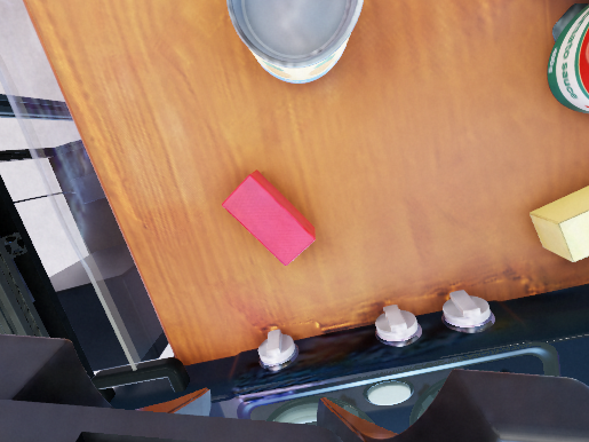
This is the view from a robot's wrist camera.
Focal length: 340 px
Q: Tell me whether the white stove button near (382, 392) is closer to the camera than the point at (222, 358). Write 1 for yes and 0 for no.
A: 1
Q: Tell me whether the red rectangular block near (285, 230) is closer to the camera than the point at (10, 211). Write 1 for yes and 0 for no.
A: 1
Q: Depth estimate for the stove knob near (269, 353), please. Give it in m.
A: 0.245 meters.
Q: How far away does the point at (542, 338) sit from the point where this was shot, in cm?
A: 22.0 centimeters.
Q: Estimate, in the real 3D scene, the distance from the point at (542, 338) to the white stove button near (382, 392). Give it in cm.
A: 10.6 centimeters.
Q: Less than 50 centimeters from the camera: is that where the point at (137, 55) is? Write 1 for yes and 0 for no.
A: 1
